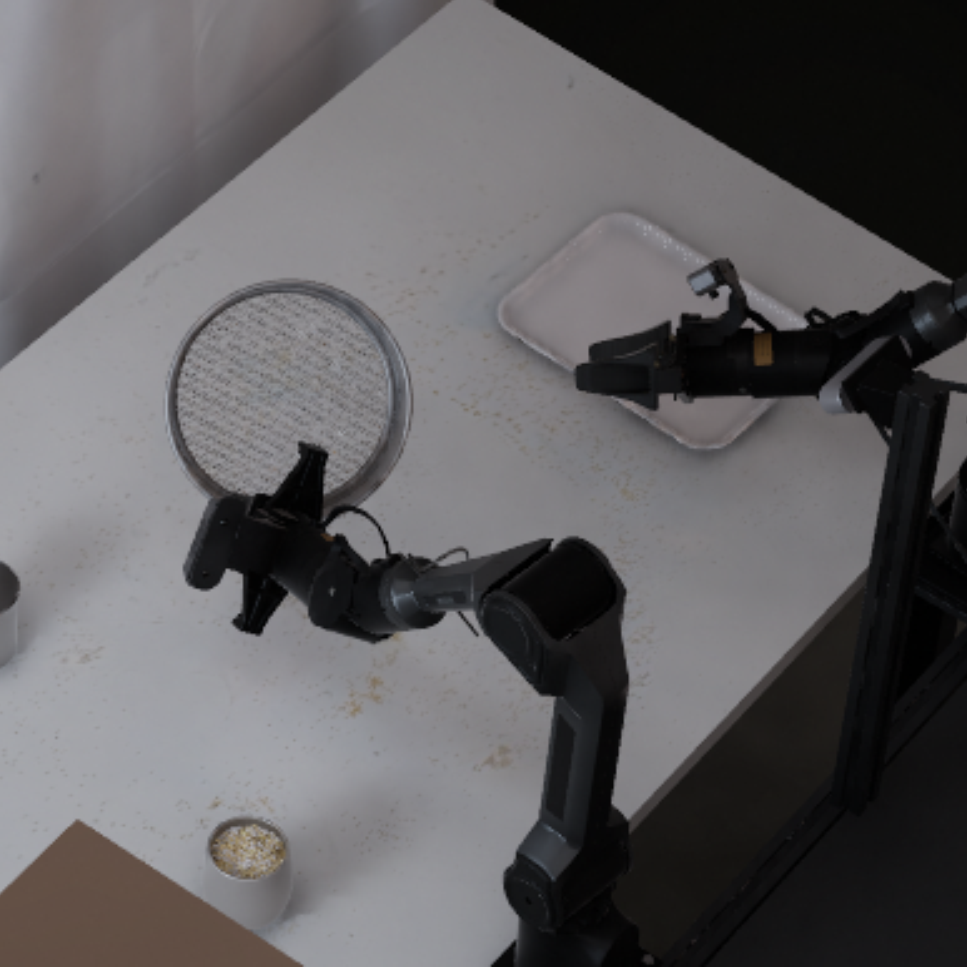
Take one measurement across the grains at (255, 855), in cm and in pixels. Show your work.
Actual span ≈ 5.6 cm
Endpoints: (218, 836), (277, 866)
Span in the image = sqrt((277 - 218)^2 + (866 - 836)^2) = 66 px
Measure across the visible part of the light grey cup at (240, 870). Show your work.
Actual span ≈ 7.5 cm
Endpoints: (203, 865), (292, 878)
Span in the image = sqrt((292 - 203)^2 + (878 - 865)^2) = 90 px
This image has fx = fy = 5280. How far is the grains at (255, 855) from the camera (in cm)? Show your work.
Distance from the camera = focal length * actual span / span in the image = 5280 * 5.6 / 66 = 448.0 cm
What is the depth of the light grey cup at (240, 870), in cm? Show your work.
Distance from the camera = focal length * actual span / span in the image = 5280 * 7.5 / 90 = 440.0 cm
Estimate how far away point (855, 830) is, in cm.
444.9
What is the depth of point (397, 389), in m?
4.457
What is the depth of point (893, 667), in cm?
433.5
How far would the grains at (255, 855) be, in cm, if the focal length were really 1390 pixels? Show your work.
Distance from the camera = focal length * actual span / span in the image = 1390 * 5.6 / 66 = 117.9 cm
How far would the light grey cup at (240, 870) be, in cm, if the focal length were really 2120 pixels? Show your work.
Distance from the camera = focal length * actual span / span in the image = 2120 * 7.5 / 90 = 176.7 cm
